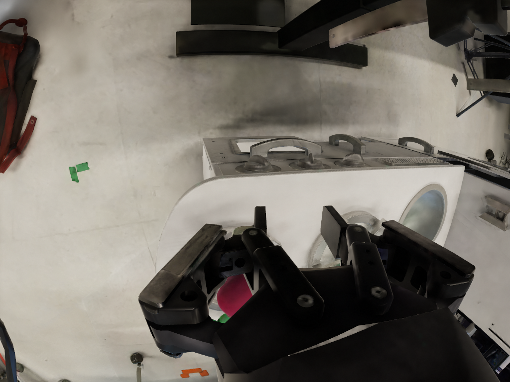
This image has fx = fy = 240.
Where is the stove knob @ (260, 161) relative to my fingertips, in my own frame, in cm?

About 2 centimeters to the left, 1 centimeter up and 15 centimeters forward.

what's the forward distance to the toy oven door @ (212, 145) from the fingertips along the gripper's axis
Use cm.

34 centimeters ahead.

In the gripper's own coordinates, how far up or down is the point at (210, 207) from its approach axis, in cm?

In gripper coordinates, the vertical correction needed to align with the point at (210, 207) is 3 centimeters down.

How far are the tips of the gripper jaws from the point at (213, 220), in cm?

About 13 centimeters straight-line.

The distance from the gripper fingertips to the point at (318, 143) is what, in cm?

Something like 43 centimeters.

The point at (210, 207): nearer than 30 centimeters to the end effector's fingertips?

Yes.

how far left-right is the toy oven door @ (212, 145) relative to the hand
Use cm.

Around 11 centimeters to the left.

